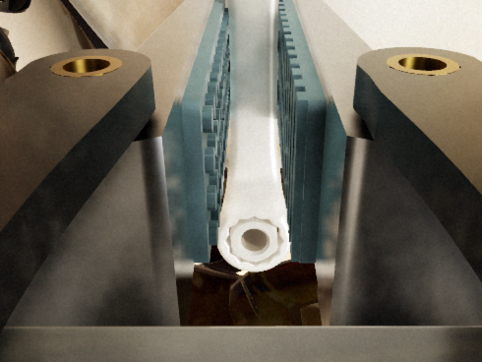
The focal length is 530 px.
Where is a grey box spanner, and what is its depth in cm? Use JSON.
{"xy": [246, 238], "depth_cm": 13.9}
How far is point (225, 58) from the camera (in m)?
0.094
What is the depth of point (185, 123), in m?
0.057
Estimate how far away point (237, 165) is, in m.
0.112
